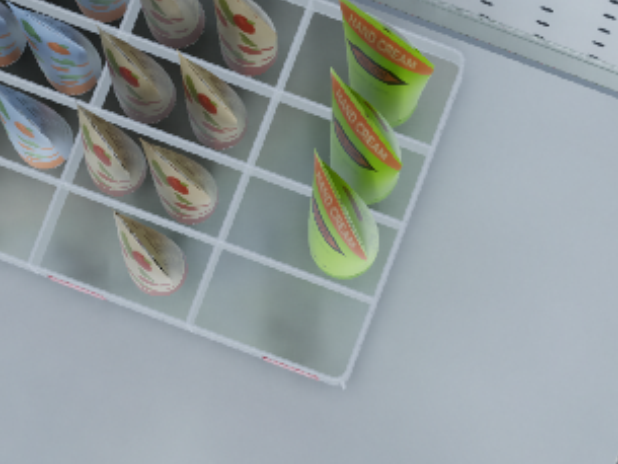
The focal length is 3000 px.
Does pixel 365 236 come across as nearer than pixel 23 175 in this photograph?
Yes

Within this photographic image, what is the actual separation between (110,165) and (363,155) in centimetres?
10.3

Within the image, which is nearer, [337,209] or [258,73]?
[337,209]

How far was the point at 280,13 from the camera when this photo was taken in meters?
1.28

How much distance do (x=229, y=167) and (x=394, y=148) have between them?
16.0 centimetres

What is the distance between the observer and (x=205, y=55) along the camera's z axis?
128.0 cm

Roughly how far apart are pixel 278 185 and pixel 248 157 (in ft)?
0.06

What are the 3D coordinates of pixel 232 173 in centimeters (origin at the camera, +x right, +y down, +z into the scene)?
(-3.3, -2.5, 127.4)

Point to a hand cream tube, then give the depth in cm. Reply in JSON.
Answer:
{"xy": [355, 148], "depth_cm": 115.0}

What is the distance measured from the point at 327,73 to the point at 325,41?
14 mm

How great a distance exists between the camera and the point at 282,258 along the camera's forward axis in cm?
127.0

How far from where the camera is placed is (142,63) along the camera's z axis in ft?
3.86

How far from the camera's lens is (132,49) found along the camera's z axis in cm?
118.2

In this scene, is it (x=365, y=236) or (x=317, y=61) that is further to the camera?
(x=317, y=61)

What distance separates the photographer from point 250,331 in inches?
49.88

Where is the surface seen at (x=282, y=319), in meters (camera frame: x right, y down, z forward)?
(-0.011, 0.037, 1.267)

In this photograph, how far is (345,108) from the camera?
3.712ft

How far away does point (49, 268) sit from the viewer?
1272 mm
